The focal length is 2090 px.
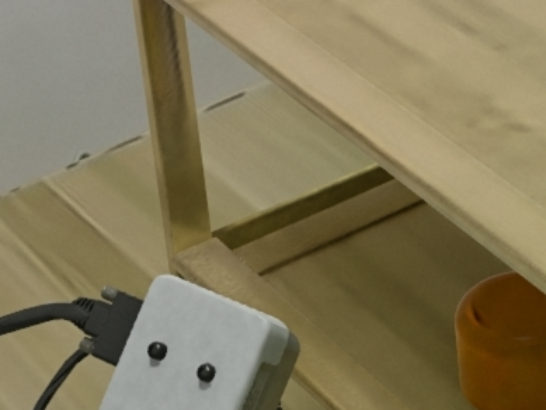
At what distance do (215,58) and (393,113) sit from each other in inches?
23.73

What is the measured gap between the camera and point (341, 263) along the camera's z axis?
2.949 feet

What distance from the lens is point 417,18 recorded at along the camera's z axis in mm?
783

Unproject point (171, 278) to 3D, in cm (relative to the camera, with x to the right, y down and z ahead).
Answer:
(-3.1, 2.3, 64.8)

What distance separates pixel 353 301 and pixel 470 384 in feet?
0.29

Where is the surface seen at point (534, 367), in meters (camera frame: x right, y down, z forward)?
(0.097, 0.060, 0.782)

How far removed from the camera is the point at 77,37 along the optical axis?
1.25 meters

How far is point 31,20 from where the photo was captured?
1.22m

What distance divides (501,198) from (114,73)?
62.5 cm

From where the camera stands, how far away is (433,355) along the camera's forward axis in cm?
83.9

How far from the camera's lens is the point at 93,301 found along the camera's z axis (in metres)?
0.67

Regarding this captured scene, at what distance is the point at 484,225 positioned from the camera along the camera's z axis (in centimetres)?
66.6

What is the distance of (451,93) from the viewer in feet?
2.42
